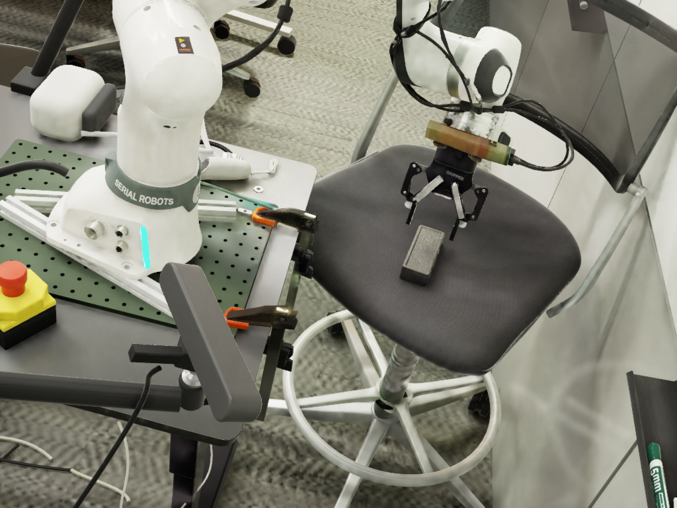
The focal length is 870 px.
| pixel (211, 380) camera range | 0.72 metres |
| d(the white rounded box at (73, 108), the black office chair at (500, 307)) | 0.78 metres |
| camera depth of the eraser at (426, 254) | 1.52 metres |
